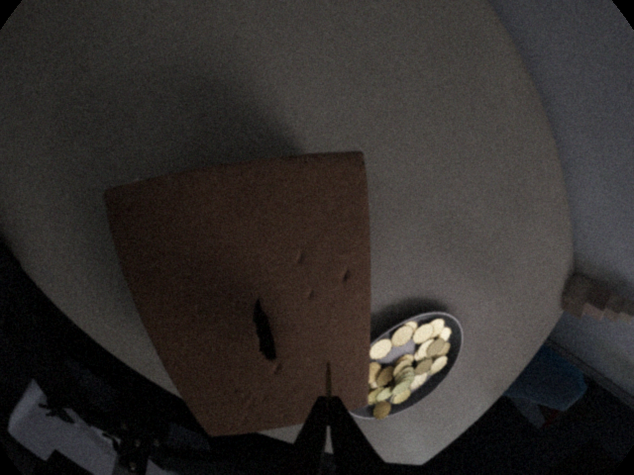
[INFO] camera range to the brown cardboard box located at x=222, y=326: 5.1in
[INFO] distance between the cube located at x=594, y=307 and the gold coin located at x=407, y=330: 22.6in
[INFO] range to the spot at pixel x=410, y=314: 11.9in
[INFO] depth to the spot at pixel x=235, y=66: 7.2in
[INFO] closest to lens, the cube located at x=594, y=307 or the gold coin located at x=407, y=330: the gold coin
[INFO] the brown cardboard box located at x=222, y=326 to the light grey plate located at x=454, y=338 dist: 13.6in
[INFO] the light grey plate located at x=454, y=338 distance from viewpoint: 13.2in
